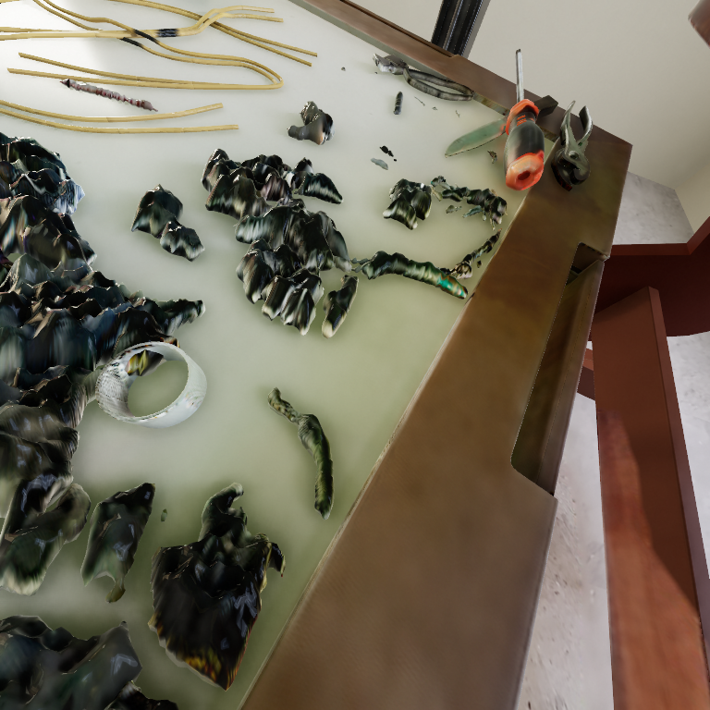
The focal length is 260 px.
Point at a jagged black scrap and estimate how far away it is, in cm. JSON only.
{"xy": [216, 618], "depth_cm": 8.4}
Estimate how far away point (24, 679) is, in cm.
7.7
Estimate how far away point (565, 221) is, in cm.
24.3
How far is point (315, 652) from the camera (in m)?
0.095
